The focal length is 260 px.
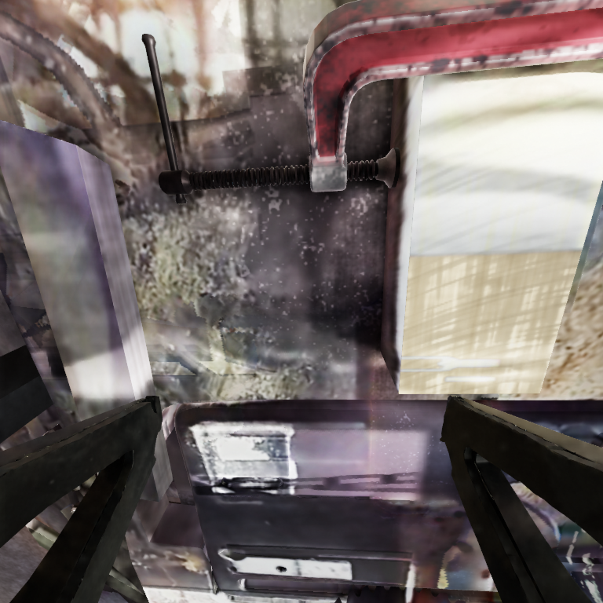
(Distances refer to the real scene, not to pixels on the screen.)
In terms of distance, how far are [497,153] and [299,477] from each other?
0.253m

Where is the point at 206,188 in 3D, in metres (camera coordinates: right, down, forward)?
(-0.051, -0.061, 0.141)

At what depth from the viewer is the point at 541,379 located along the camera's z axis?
0.130 m

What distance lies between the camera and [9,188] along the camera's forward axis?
5.36 inches

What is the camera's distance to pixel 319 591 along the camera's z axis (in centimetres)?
28.0

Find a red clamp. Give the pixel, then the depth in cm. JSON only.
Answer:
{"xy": [421, 27], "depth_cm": 7.5}

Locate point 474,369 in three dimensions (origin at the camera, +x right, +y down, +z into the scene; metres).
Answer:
(0.086, 0.034, 0.131)

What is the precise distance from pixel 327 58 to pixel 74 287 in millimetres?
170

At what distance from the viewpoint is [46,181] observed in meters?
0.134

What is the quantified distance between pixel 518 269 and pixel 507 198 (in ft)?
0.102

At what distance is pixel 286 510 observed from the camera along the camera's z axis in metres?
0.239

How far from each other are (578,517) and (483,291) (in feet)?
0.311

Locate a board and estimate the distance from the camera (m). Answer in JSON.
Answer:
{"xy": [89, 322], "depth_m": 0.159}

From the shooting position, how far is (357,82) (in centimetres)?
8.9

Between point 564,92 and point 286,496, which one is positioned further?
point 286,496

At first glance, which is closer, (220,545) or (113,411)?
(113,411)

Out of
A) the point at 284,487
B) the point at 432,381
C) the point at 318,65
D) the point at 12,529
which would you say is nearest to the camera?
the point at 12,529

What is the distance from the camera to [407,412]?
198mm

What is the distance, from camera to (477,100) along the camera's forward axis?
0.095 meters
